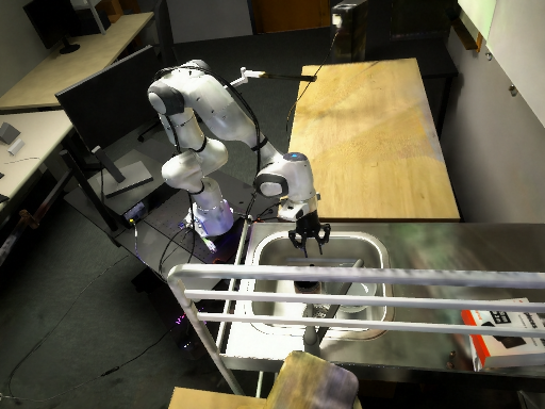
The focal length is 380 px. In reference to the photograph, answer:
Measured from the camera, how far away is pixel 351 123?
1.80 meters

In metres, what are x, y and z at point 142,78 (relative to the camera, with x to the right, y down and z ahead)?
(-0.597, -0.578, 1.726)

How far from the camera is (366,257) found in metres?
1.36

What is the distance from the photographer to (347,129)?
69.73 inches

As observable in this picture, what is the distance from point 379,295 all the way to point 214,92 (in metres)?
0.82

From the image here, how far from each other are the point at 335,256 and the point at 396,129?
0.70 m

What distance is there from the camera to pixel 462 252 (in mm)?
1221

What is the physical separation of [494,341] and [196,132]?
1.05m

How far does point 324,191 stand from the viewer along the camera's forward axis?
150.3 cm

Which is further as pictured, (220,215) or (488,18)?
(220,215)

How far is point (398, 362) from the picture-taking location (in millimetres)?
1012

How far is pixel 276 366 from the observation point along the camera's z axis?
1.03 metres

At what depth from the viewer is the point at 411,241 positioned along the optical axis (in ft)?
4.20

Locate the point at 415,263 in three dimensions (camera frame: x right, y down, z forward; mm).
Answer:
(463, 191, 1218)

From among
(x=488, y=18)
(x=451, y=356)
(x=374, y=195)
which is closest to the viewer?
(x=451, y=356)

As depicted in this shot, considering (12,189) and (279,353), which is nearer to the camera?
(279,353)

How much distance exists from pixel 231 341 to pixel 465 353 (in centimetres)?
64.8
